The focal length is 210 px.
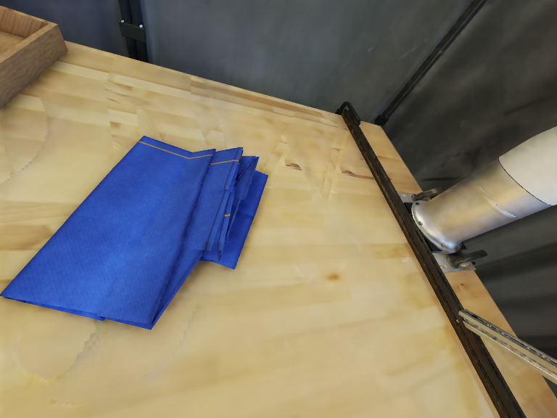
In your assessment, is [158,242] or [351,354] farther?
[351,354]

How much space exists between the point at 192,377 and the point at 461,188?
1.567 feet

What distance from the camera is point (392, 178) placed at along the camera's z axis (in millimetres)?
514

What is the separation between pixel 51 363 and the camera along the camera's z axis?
0.553ft

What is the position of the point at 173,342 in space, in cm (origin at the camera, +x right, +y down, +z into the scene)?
(-10.3, 13.1, 20.2)

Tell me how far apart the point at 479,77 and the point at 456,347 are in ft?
2.485

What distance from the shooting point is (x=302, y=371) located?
226 mm

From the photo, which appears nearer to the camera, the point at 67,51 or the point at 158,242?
the point at 158,242

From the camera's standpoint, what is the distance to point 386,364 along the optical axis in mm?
262

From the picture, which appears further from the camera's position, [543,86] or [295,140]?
[543,86]

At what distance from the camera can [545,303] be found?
53.3 centimetres

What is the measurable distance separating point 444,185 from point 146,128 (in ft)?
2.886

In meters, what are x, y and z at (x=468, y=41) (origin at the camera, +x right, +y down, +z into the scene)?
(0.585, -0.516, 0.631)

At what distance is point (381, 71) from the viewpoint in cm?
72.3

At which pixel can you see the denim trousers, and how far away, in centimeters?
(114,279), 20.5 centimeters

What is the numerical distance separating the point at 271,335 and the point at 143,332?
0.428 feet

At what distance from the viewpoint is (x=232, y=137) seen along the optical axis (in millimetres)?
392

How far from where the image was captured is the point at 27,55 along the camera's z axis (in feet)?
0.958
